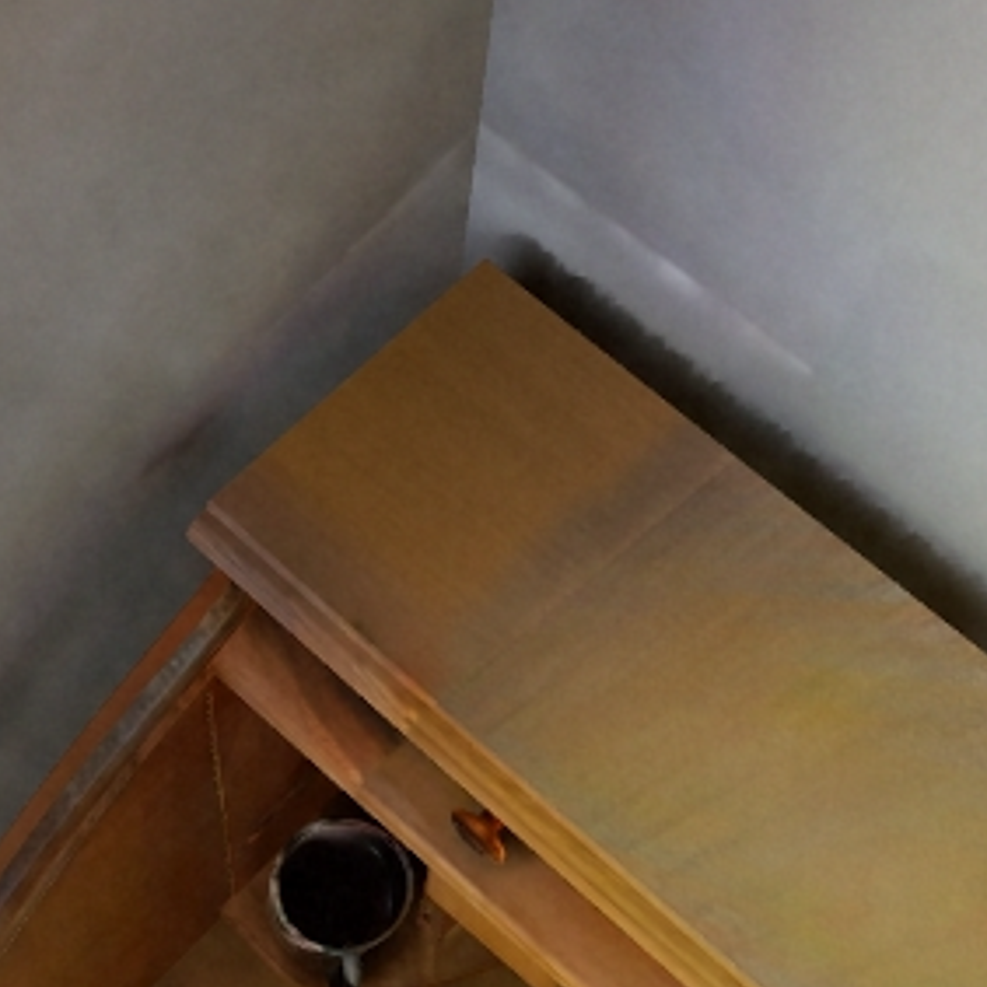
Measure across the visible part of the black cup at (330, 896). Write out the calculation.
Real span ≈ 7.8 cm
Endpoints: (276, 862), (391, 934)
Apparent span = √((391 - 276)² + (934 - 862)²) = 136 px
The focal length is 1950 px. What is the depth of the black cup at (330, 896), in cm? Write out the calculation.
Depth = focal length · real span / apparent span = 1950 · 7.8 / 136 = 111.8 cm
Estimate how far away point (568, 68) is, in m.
0.863
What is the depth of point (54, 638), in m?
0.927
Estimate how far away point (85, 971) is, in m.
1.043
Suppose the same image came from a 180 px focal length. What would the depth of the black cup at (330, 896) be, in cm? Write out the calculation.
Depth = focal length · real span / apparent span = 180 · 7.8 / 136 = 10.3 cm
